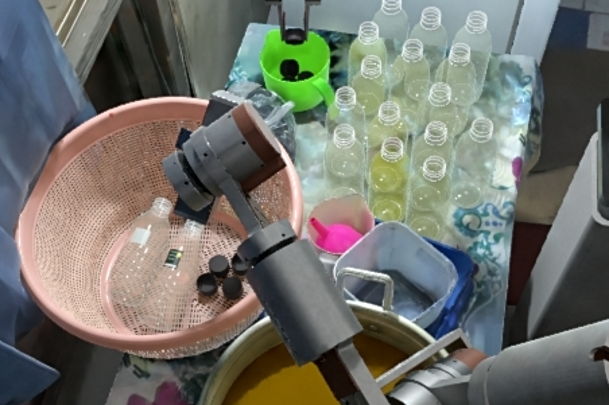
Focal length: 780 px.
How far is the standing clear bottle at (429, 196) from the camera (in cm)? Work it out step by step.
Real span ~ 6.1 cm
Endpoints: (408, 192), (449, 201)
Span in the image = sqrt((449 - 408)**2 + (201 - 192)**2) = 42 px
Depth = focal length * real span / span in the image = 780 * 6.1 / 42 = 113.3 cm
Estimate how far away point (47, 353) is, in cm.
136.1
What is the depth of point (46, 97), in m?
1.040
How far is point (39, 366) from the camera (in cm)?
94.6
